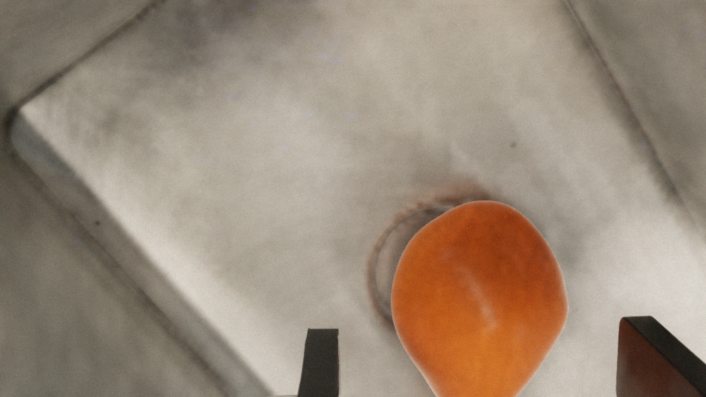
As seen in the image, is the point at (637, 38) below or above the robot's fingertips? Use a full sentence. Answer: The point at (637, 38) appears above the robot's fingertips in the image.
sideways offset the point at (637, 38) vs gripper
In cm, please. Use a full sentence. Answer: Taken left-right from the claw, the point at (637, 38) is located 4.2 centimetres right.
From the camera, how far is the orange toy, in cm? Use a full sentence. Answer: The orange toy appears at a camera distance of 17.3 centimetres.
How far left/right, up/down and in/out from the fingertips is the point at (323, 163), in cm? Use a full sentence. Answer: I can touch the point at (323, 163) with my fingertips by moving 3.6 centimetres left, 3.8 centimetres up and 3.0 centimetres forward.
